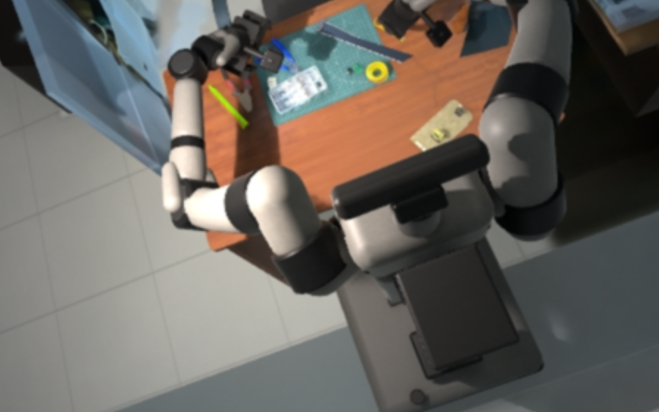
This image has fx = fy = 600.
> How far into the scene is the beige circuit board at (443,133), counting from the camera? Use m. Roughly is fine.
Along the camera's viewing axis, the beige circuit board at (443,133) is 1.3 m out.
> How far are the clear parts box at (306,83) and the green cutting mat at (347,89) from each other? Use m. Roughly is fine.
Measured point to point, the clear parts box at (306,83) and the green cutting mat at (347,89) are 0.1 m apart.
> I'd like the distance from the camera to the light blue panel at (84,66). Use m. Roughly is fine.
The light blue panel at (84,66) appears at a camera distance of 1.6 m.
